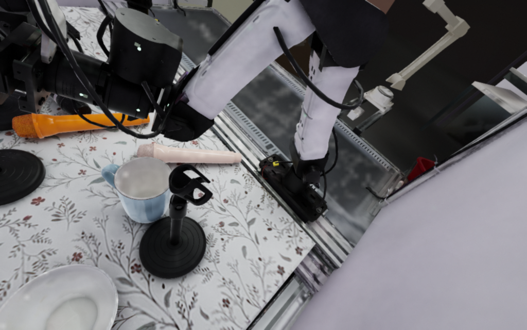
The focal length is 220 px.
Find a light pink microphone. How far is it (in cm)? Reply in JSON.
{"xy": [226, 156], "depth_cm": 54.7}
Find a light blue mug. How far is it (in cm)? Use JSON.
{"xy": [148, 185], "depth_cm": 43.2}
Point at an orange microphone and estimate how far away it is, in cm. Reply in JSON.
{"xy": [38, 127], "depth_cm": 42.2}
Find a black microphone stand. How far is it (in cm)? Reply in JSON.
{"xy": [174, 235], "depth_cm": 36.0}
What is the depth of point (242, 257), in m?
0.441
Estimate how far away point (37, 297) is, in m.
0.290
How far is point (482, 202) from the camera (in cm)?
28.3
